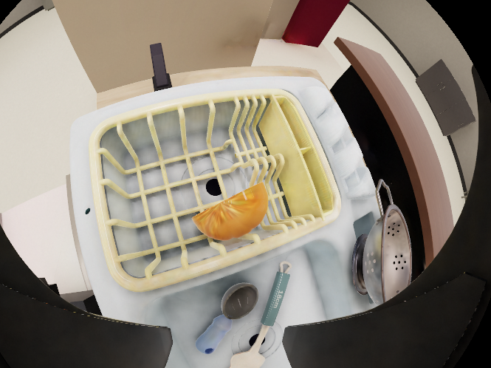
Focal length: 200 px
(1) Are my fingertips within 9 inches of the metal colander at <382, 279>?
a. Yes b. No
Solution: a. Yes
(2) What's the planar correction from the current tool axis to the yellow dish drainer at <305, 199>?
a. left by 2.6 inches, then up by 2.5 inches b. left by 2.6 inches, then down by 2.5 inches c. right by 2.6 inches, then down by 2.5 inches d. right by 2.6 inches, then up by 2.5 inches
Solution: d. right by 2.6 inches, then up by 2.5 inches
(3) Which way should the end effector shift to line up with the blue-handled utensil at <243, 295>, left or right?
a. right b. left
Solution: a. right
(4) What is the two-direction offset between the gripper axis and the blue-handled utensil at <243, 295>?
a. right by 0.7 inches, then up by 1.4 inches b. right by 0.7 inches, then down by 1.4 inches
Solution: b. right by 0.7 inches, then down by 1.4 inches
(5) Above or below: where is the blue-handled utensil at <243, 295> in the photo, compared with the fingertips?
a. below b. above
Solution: b. above
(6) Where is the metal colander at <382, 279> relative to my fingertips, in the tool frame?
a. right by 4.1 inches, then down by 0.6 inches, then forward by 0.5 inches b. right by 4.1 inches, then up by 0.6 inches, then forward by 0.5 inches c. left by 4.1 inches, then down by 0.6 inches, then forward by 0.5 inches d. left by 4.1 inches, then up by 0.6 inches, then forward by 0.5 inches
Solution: b. right by 4.1 inches, then up by 0.6 inches, then forward by 0.5 inches
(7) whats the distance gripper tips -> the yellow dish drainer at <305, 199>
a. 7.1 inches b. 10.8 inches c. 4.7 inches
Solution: c. 4.7 inches
